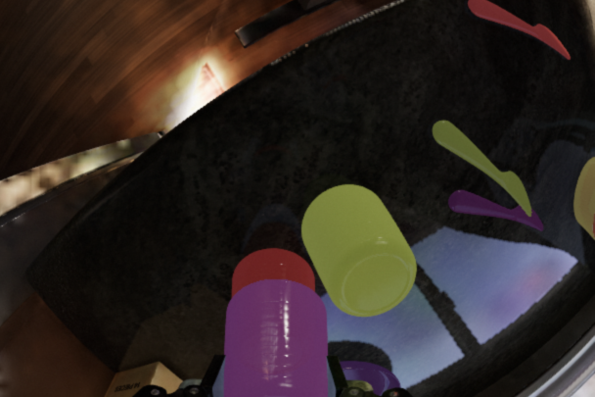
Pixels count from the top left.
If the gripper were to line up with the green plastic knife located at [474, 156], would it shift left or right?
Right, that's it.
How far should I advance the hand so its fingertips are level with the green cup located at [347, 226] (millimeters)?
About 9 mm along the axis.
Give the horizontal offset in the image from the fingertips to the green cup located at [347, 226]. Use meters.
About 0.04 m right.
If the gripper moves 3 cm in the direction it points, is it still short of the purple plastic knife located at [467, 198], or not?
Yes.
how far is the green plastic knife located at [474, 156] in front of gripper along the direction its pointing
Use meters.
Approximately 0.05 m.
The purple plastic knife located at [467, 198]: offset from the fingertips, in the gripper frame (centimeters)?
Move 17 cm right, 11 cm up and 6 cm forward.
